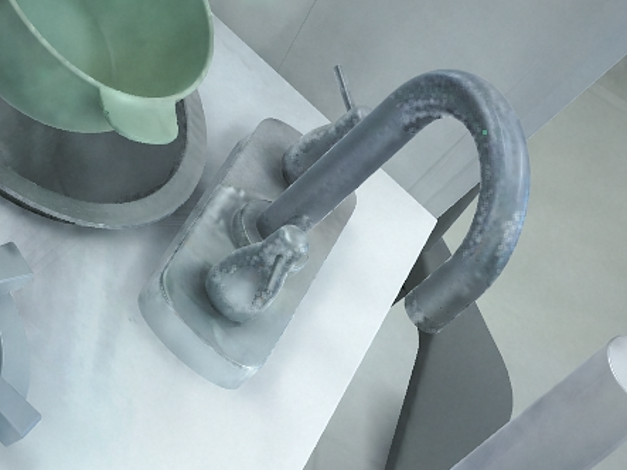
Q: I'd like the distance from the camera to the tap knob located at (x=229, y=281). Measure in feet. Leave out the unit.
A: 4.6
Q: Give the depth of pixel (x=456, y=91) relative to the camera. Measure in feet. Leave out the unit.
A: 4.5
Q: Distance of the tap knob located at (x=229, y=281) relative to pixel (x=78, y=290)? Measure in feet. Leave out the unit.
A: 0.2
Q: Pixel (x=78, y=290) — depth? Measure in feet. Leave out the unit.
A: 4.6
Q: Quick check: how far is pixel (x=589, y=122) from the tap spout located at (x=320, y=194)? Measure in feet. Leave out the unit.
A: 6.3
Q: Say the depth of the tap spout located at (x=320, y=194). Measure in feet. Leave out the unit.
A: 4.7
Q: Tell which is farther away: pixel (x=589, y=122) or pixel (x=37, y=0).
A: pixel (x=589, y=122)
